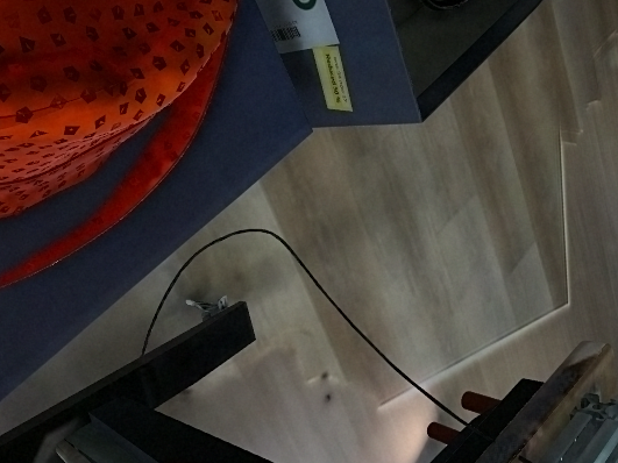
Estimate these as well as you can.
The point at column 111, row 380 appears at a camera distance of 89 cm.
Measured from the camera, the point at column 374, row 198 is 153 cm away.
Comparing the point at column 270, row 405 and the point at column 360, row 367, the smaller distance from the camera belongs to the point at column 270, row 405.
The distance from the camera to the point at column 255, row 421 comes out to 127 cm.
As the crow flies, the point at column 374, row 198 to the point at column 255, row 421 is 57 cm.
